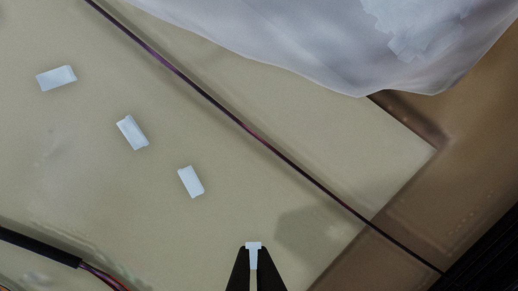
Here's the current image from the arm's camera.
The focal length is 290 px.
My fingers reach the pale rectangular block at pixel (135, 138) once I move 5 centimeters left, 4 centimeters up and 3 centimeters forward.
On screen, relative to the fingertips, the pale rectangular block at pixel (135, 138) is higher.
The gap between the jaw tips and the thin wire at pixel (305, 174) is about 4 centimeters.
